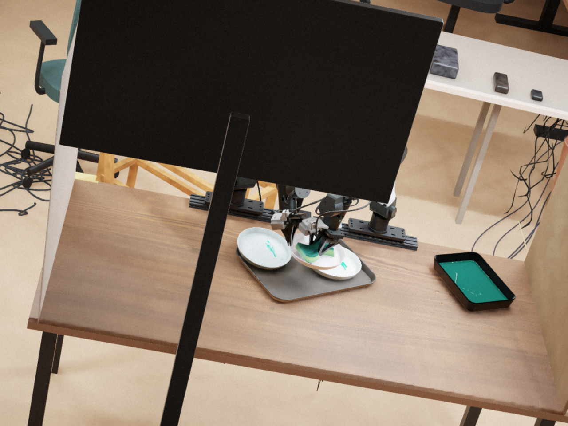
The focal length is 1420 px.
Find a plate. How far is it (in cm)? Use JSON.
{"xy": [252, 245], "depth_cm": 461.8}
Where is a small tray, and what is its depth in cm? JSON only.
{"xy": [474, 294], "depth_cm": 468.2}
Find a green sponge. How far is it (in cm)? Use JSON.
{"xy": [307, 253], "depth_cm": 443.4}
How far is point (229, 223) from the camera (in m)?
4.74
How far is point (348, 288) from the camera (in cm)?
454.4
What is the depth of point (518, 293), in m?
4.77
